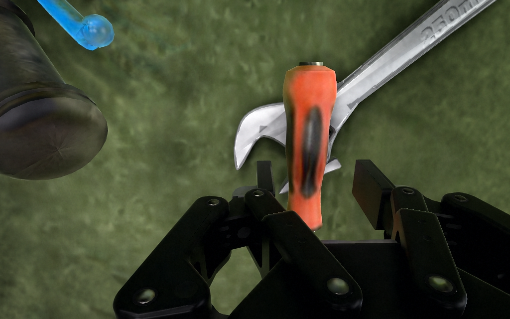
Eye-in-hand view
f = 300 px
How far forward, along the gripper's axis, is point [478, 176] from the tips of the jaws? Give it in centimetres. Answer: 4.2 centimetres
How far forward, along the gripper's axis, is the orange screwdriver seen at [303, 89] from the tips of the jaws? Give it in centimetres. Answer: 0.9 centimetres
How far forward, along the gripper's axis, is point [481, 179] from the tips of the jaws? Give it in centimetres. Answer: 4.2 centimetres
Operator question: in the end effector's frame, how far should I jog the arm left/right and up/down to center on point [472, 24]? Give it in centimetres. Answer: Right 11.6 centimetres, up 8.2 centimetres
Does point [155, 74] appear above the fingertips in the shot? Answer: Yes
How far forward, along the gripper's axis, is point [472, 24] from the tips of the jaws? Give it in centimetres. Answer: 6.4 centimetres
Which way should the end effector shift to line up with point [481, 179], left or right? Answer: Right
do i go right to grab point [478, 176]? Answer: Yes
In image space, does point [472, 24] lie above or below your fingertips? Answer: Above
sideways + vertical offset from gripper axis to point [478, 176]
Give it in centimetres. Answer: Right 13.5 centimetres, down 2.3 centimetres
